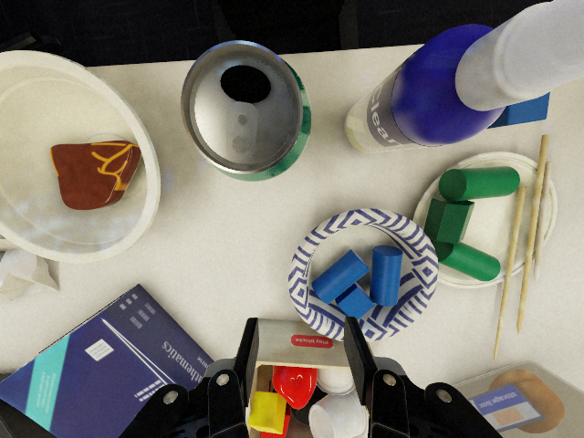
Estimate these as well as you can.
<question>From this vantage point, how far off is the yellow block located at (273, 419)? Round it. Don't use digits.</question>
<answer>Twenty-two centimetres.</answer>
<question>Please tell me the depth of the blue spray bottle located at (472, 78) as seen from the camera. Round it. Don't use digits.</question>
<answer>Eight centimetres.</answer>
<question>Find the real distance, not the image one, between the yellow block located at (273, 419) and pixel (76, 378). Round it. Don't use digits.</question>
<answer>Twenty-one centimetres.</answer>
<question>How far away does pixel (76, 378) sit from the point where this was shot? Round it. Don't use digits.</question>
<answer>Twenty-three centimetres.</answer>
